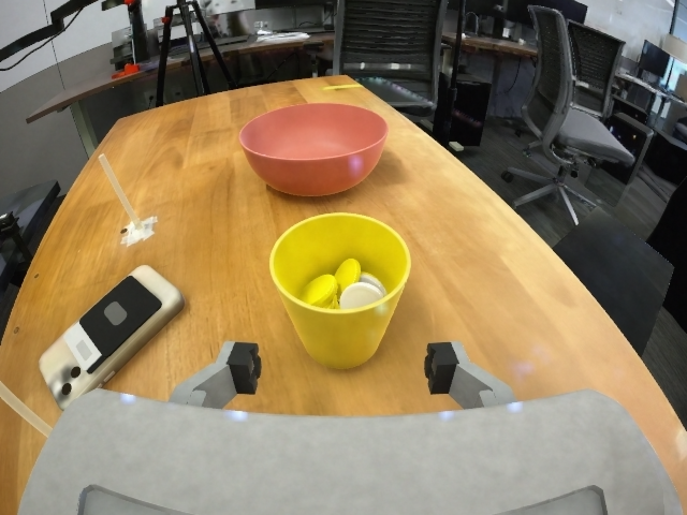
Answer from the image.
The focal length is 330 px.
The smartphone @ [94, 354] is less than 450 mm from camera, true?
yep
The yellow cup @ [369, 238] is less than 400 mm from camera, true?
yep
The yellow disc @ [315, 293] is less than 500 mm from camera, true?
yep
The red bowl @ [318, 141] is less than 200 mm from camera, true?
nope
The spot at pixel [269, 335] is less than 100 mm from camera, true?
nope
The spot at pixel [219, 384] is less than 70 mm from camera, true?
nope
